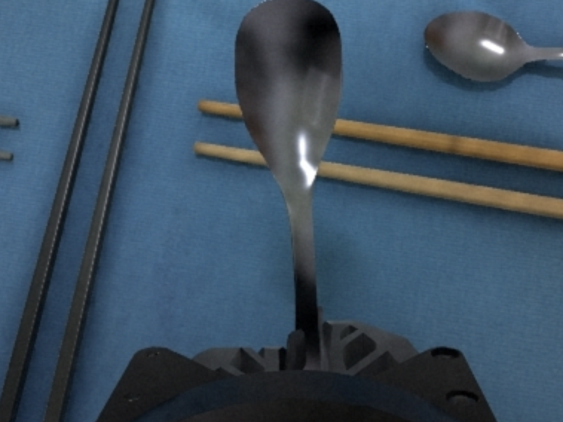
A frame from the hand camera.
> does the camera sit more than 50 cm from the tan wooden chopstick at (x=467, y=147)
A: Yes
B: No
B
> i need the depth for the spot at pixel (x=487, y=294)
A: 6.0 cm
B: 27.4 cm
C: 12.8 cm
B
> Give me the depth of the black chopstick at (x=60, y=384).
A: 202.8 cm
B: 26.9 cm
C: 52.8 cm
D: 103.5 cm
B
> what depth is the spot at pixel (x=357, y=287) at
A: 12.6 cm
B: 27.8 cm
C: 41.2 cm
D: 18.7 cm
B
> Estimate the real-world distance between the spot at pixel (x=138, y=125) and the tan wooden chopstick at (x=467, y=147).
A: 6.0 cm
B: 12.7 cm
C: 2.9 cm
B
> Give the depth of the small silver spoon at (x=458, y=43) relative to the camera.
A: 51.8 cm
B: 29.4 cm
B
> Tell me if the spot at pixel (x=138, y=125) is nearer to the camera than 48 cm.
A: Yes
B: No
A
